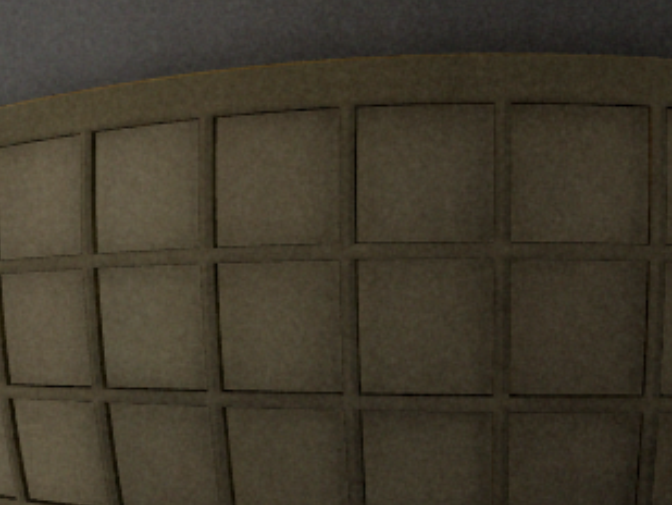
Kindly provide the distance between the spot at 314,477 and the spot at 272,327. Measure in meters. Answer in JSON.
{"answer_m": 0.032}
Distance from the spot at 381,329 to the spot at 507,207? Measure in meters. Answer in JSON.
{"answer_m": 0.034}
How far back from the lens is the spot at 529,373? Measure in meters. Answer in JSON.
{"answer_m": 0.128}
please estimate depth for the spot at 272,327
Measure in meters. Answer in JSON.
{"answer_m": 0.140}
